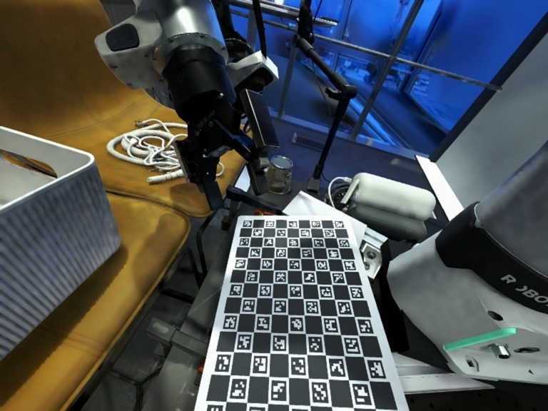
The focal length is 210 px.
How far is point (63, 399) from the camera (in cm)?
23.8
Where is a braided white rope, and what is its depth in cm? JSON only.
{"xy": [111, 145], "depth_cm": 54.4}
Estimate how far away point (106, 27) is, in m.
0.57
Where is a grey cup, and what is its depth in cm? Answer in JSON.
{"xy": [277, 183], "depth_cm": 49.3}
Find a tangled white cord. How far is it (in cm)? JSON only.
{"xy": [156, 148], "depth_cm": 55.0}
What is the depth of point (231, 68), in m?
0.27
